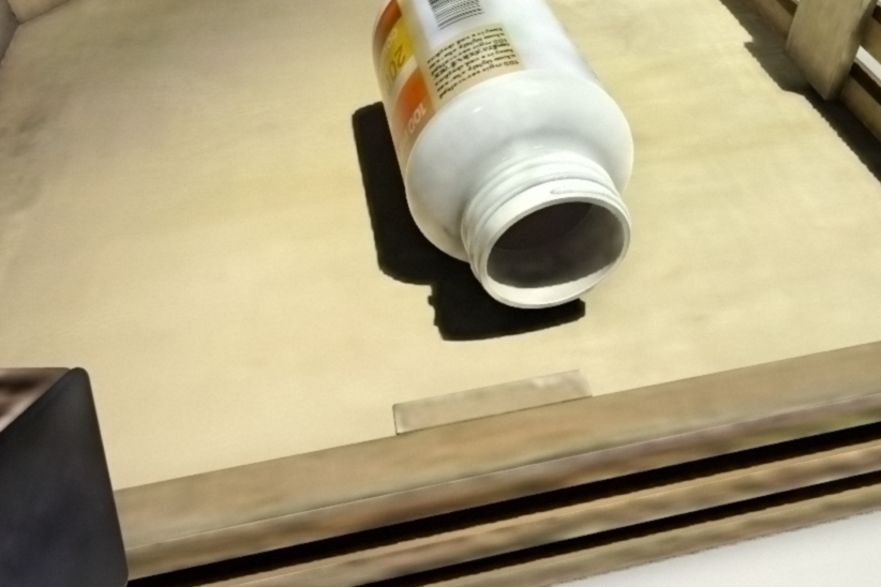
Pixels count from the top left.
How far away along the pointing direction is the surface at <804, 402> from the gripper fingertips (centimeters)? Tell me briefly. Roughly 3.1 centimetres.
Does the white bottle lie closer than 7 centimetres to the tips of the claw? no
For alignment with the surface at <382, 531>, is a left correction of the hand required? yes
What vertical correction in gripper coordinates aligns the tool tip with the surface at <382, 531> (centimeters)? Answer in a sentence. The gripper should go 4.2 centimetres down.
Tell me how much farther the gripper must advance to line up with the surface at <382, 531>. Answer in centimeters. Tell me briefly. About 3.0 centimetres.
